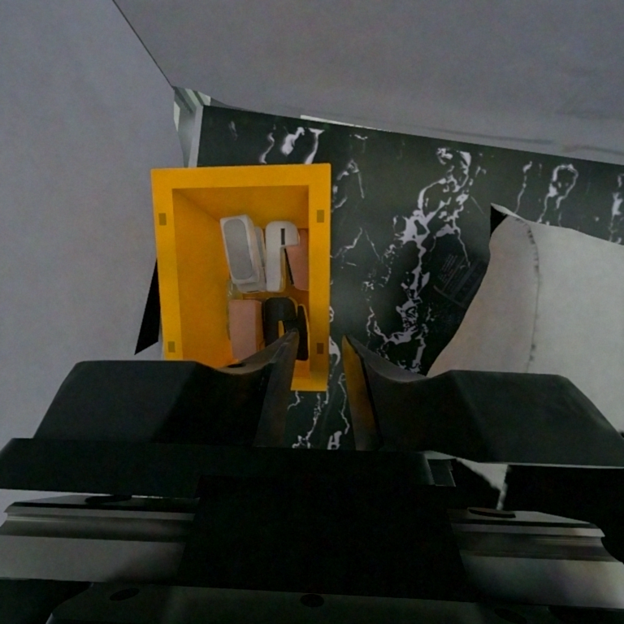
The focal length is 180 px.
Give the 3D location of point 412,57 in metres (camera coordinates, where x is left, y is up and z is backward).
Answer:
(-0.081, 0.205, -0.145)

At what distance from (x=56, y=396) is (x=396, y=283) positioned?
218 millimetres

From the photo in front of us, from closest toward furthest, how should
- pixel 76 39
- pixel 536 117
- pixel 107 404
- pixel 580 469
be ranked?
pixel 107 404, pixel 580 469, pixel 76 39, pixel 536 117

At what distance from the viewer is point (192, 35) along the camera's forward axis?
0.524ft

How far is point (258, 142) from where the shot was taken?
0.190m

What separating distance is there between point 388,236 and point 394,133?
10.1 cm

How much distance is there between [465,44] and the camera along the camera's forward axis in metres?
0.134

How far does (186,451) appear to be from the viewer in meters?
0.024

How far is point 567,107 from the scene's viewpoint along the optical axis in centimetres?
15.9

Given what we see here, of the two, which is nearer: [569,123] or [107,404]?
[107,404]

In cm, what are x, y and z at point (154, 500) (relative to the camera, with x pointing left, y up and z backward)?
(2.6, -3.1, -3.0)

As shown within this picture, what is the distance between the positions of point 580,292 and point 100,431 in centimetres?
16.0

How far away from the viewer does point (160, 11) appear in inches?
5.89

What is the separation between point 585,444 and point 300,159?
24.7 cm

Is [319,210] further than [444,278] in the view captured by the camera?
No

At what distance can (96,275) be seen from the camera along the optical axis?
6.81 inches

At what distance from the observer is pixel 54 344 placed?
15.5 cm
